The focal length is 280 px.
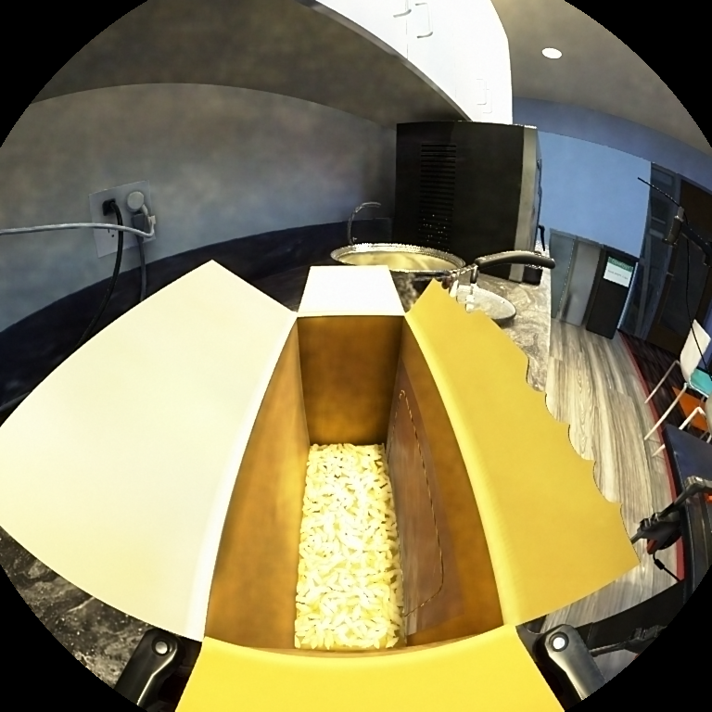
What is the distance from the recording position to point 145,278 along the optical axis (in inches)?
15.13

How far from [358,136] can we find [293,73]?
0.395 meters

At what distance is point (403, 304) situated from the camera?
1.006 feet

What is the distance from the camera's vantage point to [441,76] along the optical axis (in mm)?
388

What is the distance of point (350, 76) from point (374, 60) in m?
0.093

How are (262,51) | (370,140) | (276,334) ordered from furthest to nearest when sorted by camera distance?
(370,140) → (262,51) → (276,334)

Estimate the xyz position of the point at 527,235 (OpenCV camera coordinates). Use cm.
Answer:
(41.4, -29.1, 56.0)

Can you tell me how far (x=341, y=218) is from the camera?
2.579 feet

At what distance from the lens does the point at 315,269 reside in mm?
134

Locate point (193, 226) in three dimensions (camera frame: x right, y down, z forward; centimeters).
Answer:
(-31.8, -25.3, 45.3)

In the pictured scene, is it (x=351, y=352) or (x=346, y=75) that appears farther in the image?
(x=346, y=75)

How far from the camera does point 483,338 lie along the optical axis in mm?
63

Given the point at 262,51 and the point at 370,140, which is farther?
the point at 370,140

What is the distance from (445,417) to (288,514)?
0.067 metres

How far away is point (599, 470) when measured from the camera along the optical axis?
102.1 cm

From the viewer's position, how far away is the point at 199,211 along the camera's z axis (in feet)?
1.478

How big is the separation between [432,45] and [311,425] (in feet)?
2.404

